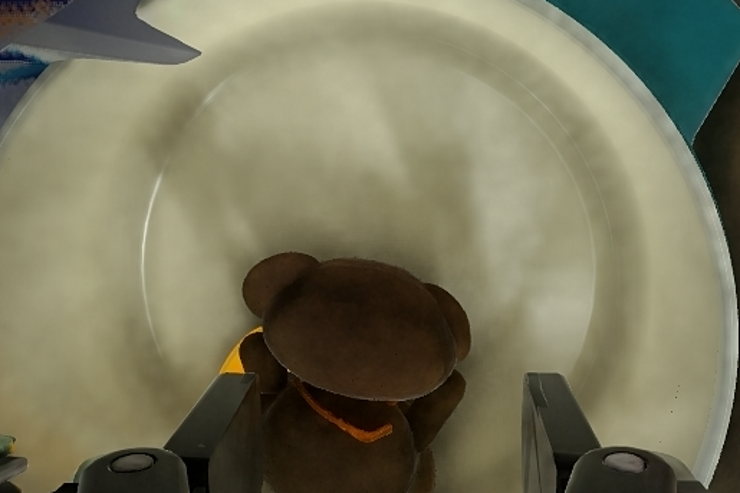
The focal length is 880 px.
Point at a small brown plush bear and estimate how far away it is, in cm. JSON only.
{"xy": [361, 431], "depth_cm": 16.5}
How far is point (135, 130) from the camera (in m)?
0.182
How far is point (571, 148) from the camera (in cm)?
18.8
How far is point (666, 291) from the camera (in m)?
0.167
